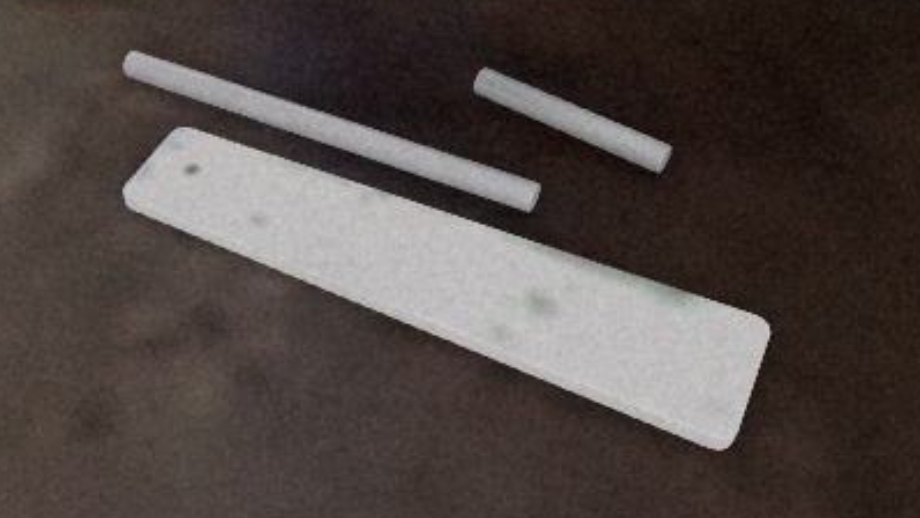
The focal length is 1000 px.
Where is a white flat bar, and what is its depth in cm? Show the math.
Pixel: (387, 237)
Endpoints: (129, 180), (753, 388)
Size in the image = sqrt((753 - 129)**2 + (388 - 180)**2) = 658 px
Real size ~ 20.1 cm
Distance from the camera = focal length * real size / size in the image = 1000 * 20.1 / 658 = 30.5 cm
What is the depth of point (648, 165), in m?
0.337
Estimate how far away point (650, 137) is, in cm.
33.8
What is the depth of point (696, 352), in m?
0.283
